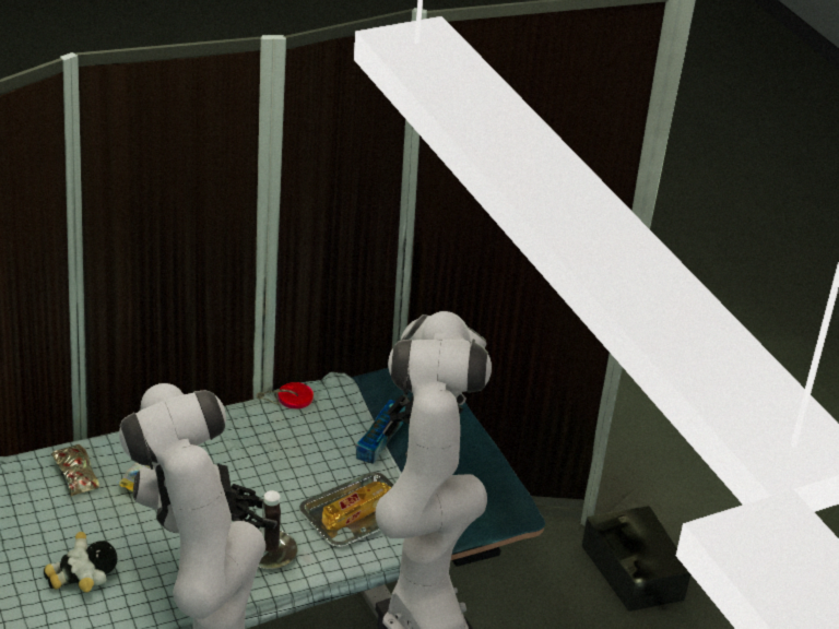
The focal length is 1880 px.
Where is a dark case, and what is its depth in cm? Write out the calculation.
Pixel: (616, 552)
Endpoints: (607, 513), (665, 603)
Size in pixels = √((665 - 607)² + (603 - 513)²) = 107 px
Real size ≈ 31.7 cm
Depth = focal length · real size / size in pixels = 1880 · 31.7 / 107 = 557.0 cm
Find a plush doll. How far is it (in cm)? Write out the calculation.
Pixel: (89, 571)
Endpoints: (67, 553), (100, 584)
Size in pixels = √((100 - 67)² + (584 - 553)²) = 45 px
Real size ≈ 10.5 cm
Depth = focal length · real size / size in pixels = 1880 · 10.5 / 45 = 438.7 cm
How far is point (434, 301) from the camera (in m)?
5.148
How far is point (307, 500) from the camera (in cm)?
459.6
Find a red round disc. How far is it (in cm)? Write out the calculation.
Pixel: (299, 396)
Endpoints: (256, 395), (313, 395)
Size in pixels = 313 - 256 = 57 px
Real size ≈ 14.8 cm
Depth = focal length · real size / size in pixels = 1880 · 14.8 / 57 = 488.1 cm
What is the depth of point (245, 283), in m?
4.758
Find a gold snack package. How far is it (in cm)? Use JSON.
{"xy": [350, 512], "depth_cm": 454.6}
